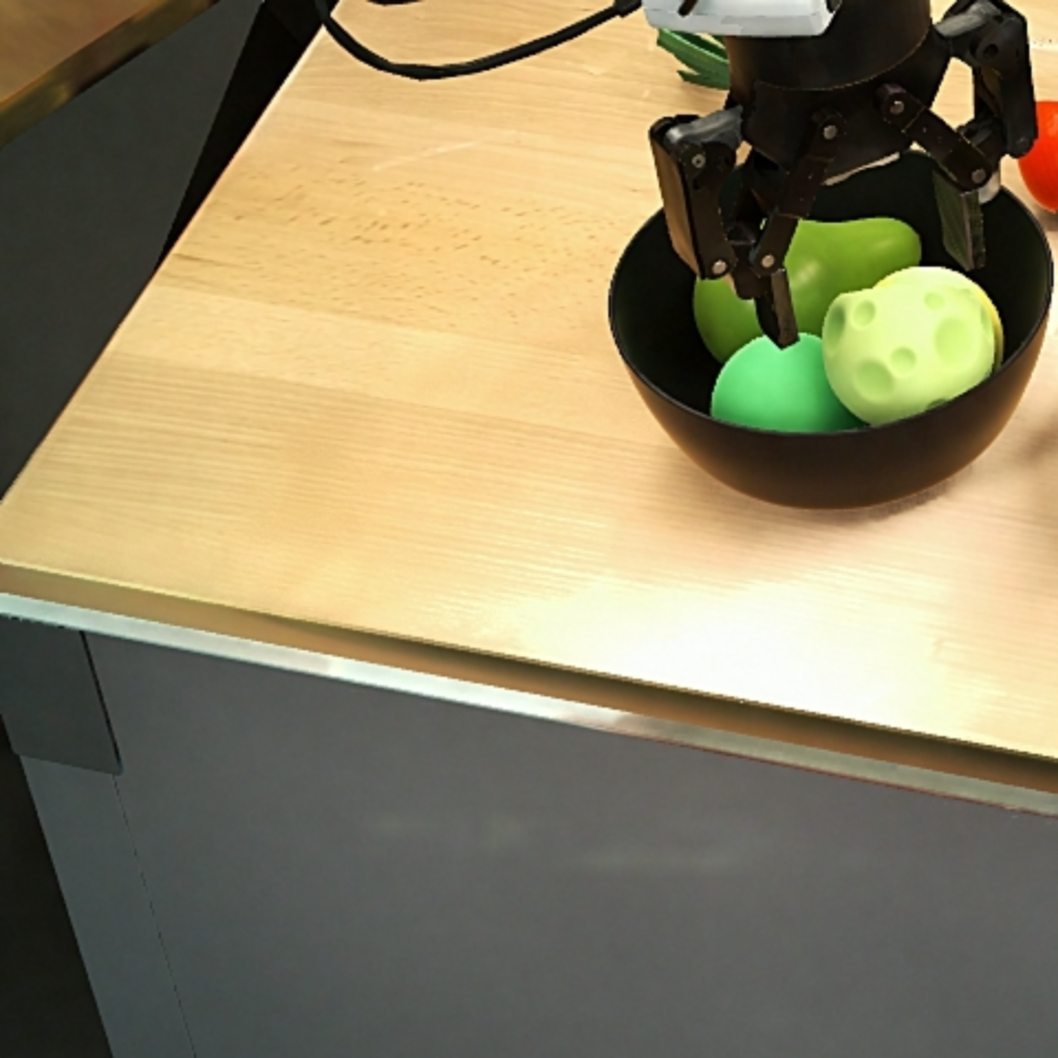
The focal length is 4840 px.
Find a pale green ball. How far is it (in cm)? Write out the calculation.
Position in the image: (944, 333)
Edge pixels: (824, 366), (994, 332)
Size in the image = √((994 − 824)² + (366 − 332)²) = 173 px
Real size ≈ 6.5 cm
Depth = focal length × real size / size in the image = 4840 × 6.5 / 173 = 181.8 cm
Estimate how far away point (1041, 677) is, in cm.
177.6
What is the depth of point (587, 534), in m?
1.856
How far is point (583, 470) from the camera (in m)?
1.882
